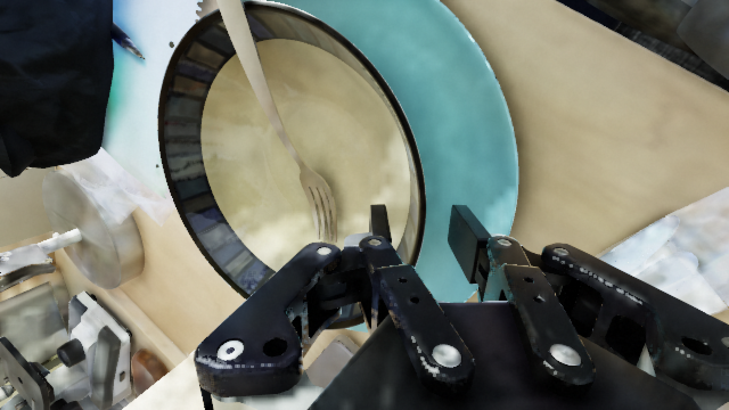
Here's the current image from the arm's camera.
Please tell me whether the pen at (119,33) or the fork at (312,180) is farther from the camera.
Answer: The pen is the farther one.
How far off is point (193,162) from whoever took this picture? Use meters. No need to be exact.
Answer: Approximately 0.26 meters.
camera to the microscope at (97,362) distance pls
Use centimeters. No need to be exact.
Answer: Depth: 52 centimeters.
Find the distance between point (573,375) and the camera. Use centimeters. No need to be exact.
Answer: 7 centimeters.
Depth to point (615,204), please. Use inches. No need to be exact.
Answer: It's about 7 inches away.
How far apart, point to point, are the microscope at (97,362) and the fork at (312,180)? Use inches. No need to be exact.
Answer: Around 21 inches, point to point.
